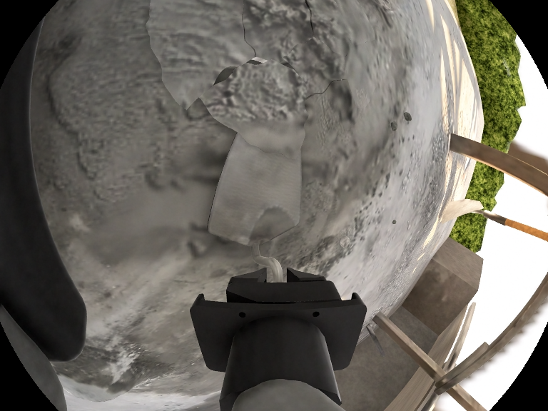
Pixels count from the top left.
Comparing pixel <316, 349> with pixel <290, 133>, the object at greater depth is pixel <290, 133>.
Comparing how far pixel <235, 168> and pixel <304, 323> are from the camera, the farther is pixel <235, 168>.
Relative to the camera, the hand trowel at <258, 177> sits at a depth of 20.4cm.
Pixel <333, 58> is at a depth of 18.1cm.
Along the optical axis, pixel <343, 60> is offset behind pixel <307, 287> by 6.7cm.
